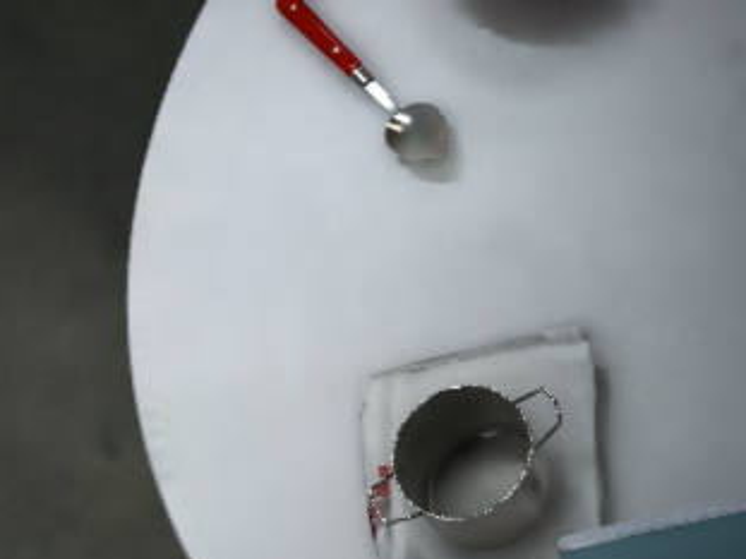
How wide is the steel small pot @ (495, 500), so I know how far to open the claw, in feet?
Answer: I'd estimate 0.3 ft.
